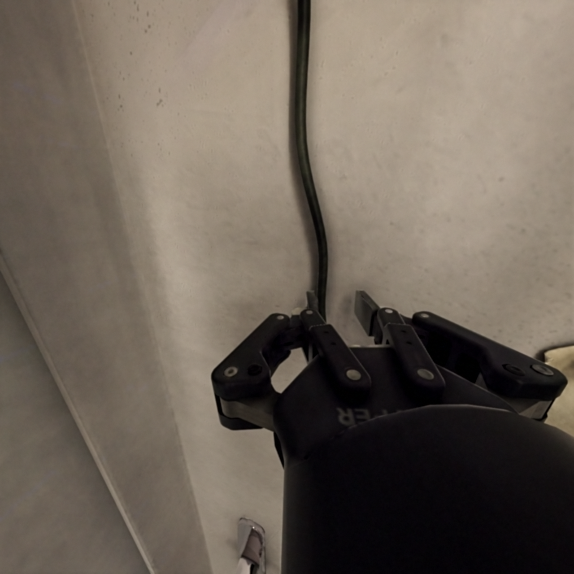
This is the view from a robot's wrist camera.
Lining my fingers up with the black cable at (299, 97) takes a sideways move of 3 centimeters left.
The three-part move needed to put the fingertips on pixel (288, 362) is 4 centimeters left, 10 centimeters down and 3 centimeters forward.
Moving straight along its axis, the tool tip reaches the level of the black cable at (299, 97) after 1 centimeter.
Pixel (170, 457) lies ahead of the gripper tips, along the gripper axis, by 6 centimeters.
In my own camera frame, to point at the black cable at (299, 97) I have to go up.
Aligning the claw with pixel (75, 282) in the gripper's own frame takes 25 centimeters left and 0 centimeters up.
Compared with the fingertips, pixel (170, 457) sits off to the side by 25 centimeters left.
